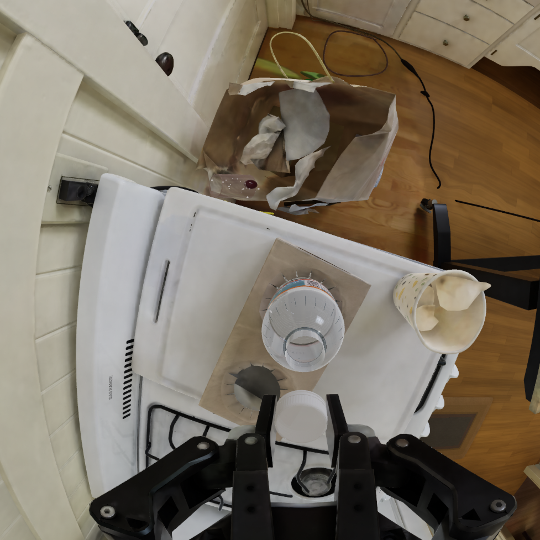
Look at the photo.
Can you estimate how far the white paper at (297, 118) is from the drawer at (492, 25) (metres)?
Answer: Best guess: 1.250 meters.
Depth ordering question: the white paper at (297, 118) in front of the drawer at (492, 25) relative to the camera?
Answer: Yes.
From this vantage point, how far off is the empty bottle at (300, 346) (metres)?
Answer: About 0.270 meters.
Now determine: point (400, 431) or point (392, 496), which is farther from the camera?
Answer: It's point (400, 431).
